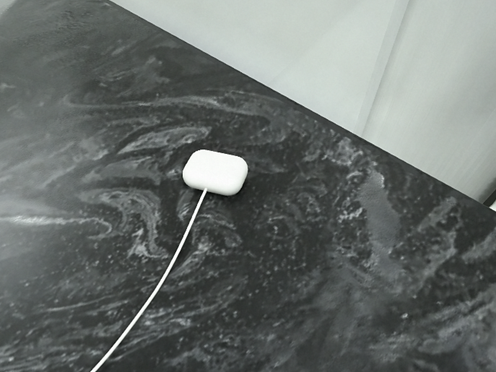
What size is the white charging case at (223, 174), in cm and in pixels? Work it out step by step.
Real size ~ 5.8 cm
Edges: (185, 165), (244, 179)
Size in pixels = sqrt((244 - 185)**2 + (179 - 165)**2) = 61 px
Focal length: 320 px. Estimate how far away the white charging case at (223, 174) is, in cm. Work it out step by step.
Depth = focal length * real size / size in pixels = 320 * 5.8 / 61 = 30.4 cm
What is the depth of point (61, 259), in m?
0.279
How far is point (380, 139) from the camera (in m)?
0.599
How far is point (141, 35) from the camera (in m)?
0.519
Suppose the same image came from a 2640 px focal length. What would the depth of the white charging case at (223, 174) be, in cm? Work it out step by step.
Depth = focal length * real size / size in pixels = 2640 * 5.8 / 61 = 251.0 cm
